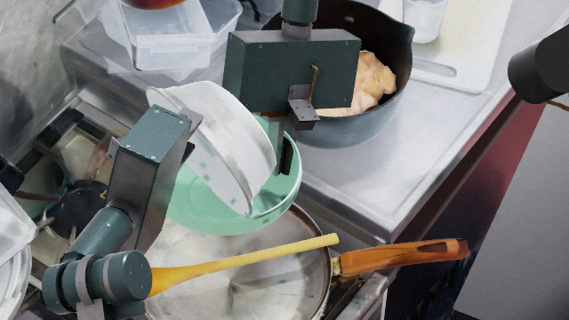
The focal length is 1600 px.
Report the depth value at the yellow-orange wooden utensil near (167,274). 2.05 metres
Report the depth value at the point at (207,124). 1.70 metres
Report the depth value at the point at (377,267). 2.06 metres
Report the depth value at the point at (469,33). 2.29 metres
